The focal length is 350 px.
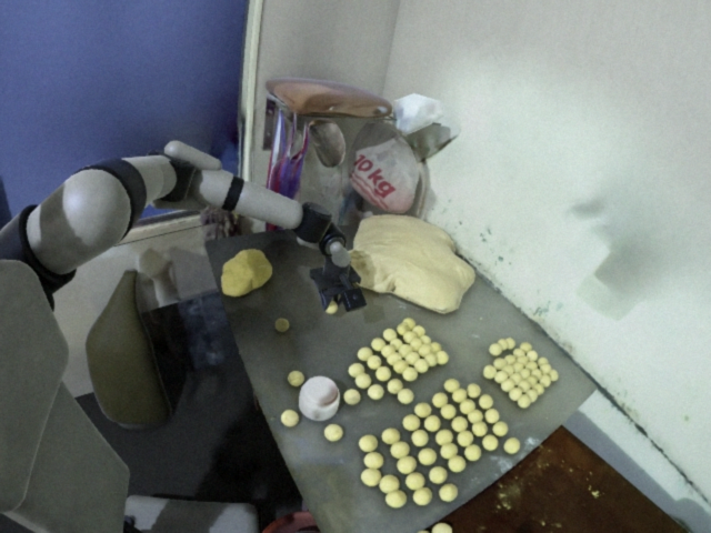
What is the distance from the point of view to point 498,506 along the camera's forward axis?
51.3 cm

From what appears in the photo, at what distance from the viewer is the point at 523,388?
740 mm

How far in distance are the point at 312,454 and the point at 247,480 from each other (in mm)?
879

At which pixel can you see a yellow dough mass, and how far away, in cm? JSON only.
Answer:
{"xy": [256, 269], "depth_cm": 91.1}

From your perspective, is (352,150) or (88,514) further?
(352,150)

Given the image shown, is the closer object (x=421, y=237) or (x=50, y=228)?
(x=50, y=228)

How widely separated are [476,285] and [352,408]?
2.079 feet

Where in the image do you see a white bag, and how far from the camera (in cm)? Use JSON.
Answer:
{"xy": [388, 160], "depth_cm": 118.4}

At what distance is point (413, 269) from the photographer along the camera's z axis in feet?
3.284

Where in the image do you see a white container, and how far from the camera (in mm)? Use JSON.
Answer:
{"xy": [317, 395], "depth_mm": 614}

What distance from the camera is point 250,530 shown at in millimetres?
873

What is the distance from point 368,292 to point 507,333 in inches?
16.34

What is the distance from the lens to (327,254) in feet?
2.306

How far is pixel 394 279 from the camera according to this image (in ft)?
3.216

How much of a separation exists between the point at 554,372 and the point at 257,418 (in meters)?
1.222

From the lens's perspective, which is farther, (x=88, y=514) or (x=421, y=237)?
(x=421, y=237)

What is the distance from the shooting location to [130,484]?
1026mm

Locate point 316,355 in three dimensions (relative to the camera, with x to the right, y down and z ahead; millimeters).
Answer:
(-87, 198, 765)

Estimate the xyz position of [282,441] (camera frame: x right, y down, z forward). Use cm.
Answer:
(-13.2, 31.8, 58.1)

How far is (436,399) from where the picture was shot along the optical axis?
0.688 metres
